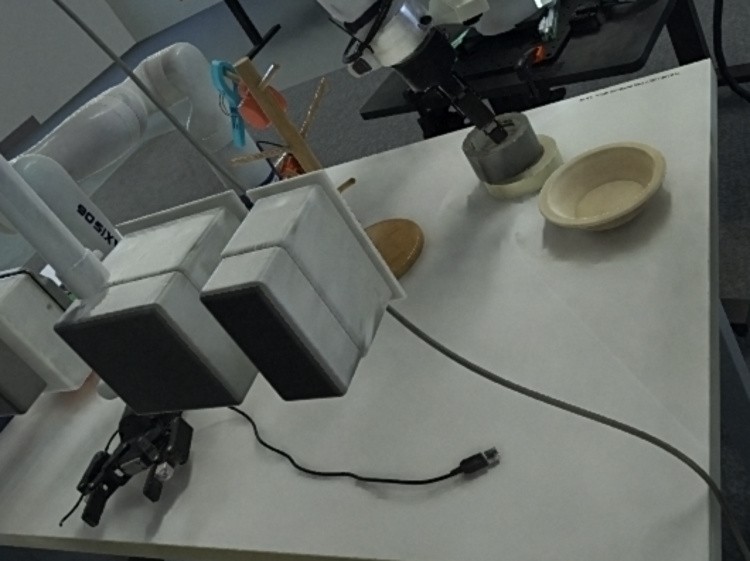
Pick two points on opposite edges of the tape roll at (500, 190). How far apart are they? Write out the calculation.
Physical span: about 11.0 cm
Edge pixels: (499, 197), (557, 144)
Span in the image = sqrt((557 - 499)^2 + (197 - 144)^2) = 79 px
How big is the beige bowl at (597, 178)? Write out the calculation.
Physical span: about 15.6 cm
Edge pixels: (544, 217), (665, 157)
Span in the image = sqrt((665 - 544)^2 + (217 - 157)^2) = 135 px
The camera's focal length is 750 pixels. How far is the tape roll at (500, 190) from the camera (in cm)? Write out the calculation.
Distance = focal length * physical span / span in the image = 750 * 11.0 / 79 = 104.4 cm
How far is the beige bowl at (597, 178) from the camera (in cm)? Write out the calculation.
Distance = focal length * physical span / span in the image = 750 * 15.6 / 135 = 86.7 cm
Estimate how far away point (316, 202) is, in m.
0.464
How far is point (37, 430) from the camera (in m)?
1.199
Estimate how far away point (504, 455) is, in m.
0.702
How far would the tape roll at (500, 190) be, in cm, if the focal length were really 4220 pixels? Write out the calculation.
Distance = focal length * physical span / span in the image = 4220 * 11.0 / 79 = 587.6 cm
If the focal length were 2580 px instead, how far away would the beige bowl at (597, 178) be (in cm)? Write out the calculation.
Distance = focal length * physical span / span in the image = 2580 * 15.6 / 135 = 298.1 cm
